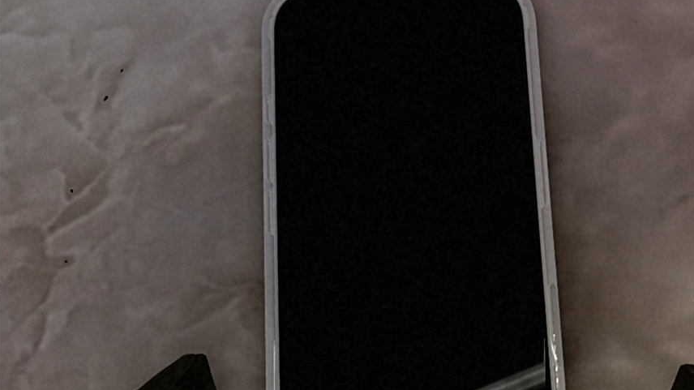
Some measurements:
### Up or down, in the image from the gripper's camera, to point the fingers at the black phone located at (361, 212)?
up

### Up or down, in the image from the gripper's camera, to point the fingers at point (241, 3)?
up

### Report fingertip-to-point (29, 258) range. No need to be exact.
12 cm

### Robot, how far forward along the tool axis is the black phone located at (361, 212) from your fingertips? No need to be exact.
4 cm

### Gripper needs to go left or right to reach the black phone located at (361, 212)?
left

